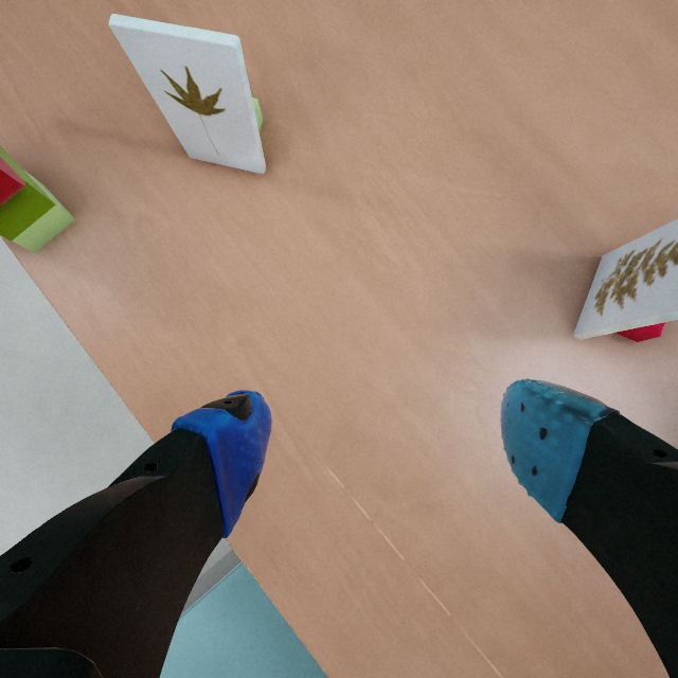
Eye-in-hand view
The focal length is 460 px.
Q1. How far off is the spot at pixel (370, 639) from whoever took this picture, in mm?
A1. The camera is 243 millimeters from the spot at pixel (370, 639).

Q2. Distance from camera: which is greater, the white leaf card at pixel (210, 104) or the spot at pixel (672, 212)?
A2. My answer is the spot at pixel (672, 212).

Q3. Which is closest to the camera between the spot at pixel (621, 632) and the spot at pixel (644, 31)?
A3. The spot at pixel (621, 632) is closer to the camera.

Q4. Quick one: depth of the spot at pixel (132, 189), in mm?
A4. Around 284 millimeters.

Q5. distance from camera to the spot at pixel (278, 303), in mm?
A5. 273 millimeters, roughly.

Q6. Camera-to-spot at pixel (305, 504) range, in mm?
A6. Depth: 254 millimeters.

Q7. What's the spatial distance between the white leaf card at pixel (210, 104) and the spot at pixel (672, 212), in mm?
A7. It comes to 284 millimeters.

